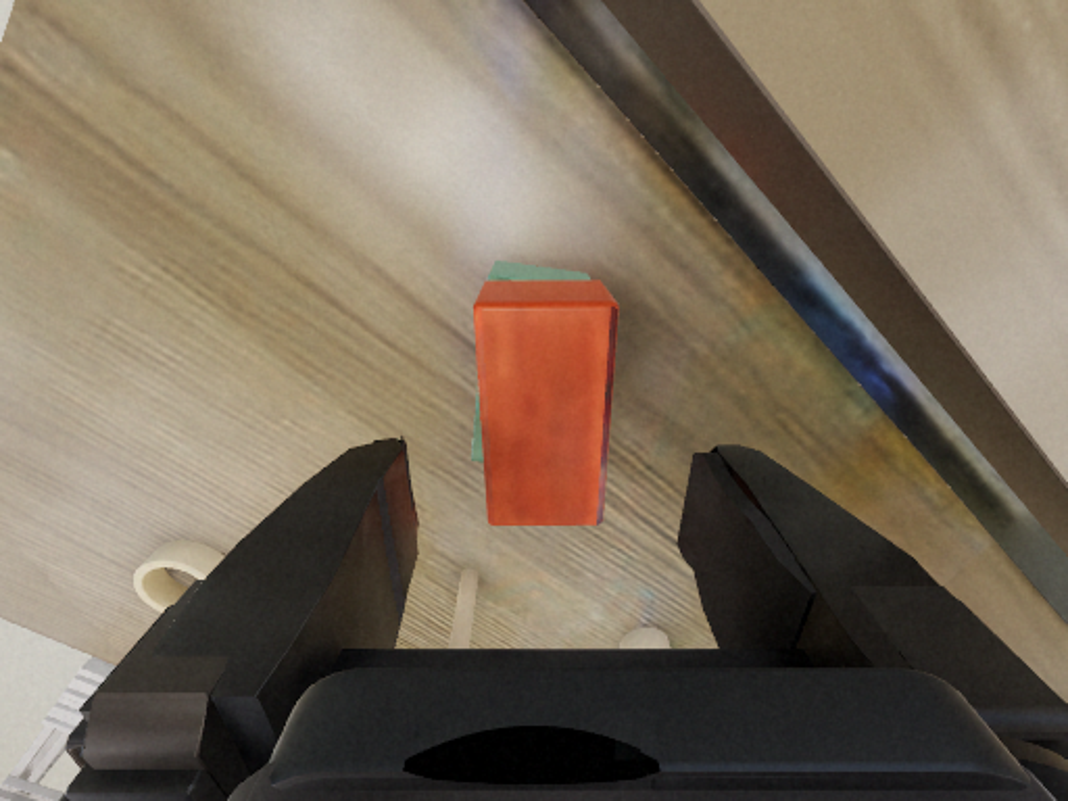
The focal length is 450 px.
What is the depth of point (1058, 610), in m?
0.27
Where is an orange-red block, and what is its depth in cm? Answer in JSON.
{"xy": [568, 409], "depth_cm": 10.3}
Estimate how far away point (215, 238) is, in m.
0.17
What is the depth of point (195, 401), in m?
0.20
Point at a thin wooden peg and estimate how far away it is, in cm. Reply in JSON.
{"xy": [468, 597], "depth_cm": 22.5}
